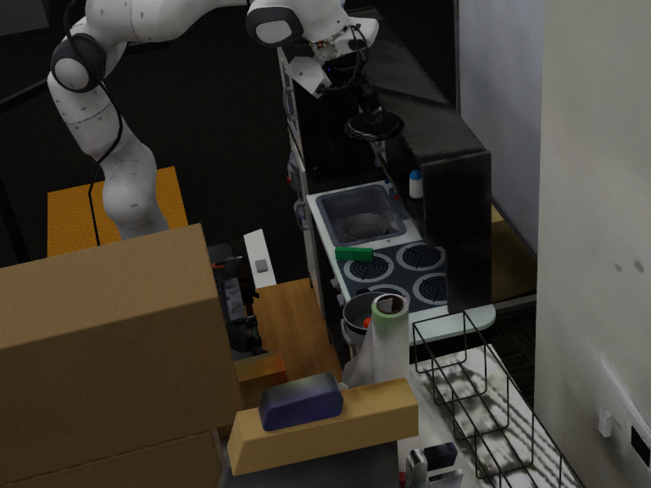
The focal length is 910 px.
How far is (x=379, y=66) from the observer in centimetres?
216.4

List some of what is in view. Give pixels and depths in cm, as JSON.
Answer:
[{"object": "sink", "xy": [376, 201], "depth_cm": 243.5}, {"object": "black wire rack", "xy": [475, 429], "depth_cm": 124.2}, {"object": "green block", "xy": [352, 254], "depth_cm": 214.6}]

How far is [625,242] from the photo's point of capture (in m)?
1.246

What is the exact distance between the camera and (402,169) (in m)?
2.089

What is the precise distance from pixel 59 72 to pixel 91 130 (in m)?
0.175

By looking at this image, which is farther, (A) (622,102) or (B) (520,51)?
(B) (520,51)

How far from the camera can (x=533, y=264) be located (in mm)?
3281

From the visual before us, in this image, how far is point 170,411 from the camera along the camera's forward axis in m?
1.122

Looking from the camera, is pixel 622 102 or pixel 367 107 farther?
pixel 367 107

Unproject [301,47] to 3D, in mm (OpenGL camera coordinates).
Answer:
(-62, 503, -2315)

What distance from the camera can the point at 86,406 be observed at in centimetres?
108.7

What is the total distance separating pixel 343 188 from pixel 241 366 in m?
1.094

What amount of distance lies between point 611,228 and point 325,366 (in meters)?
1.477

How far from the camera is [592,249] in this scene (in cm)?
135.2

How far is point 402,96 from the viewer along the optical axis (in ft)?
6.618

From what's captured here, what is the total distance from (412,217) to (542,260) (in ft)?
1.355

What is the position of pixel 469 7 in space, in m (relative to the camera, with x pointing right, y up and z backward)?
(0.389, 0.641, -2.447)

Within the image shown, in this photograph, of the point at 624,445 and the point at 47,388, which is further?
the point at 624,445
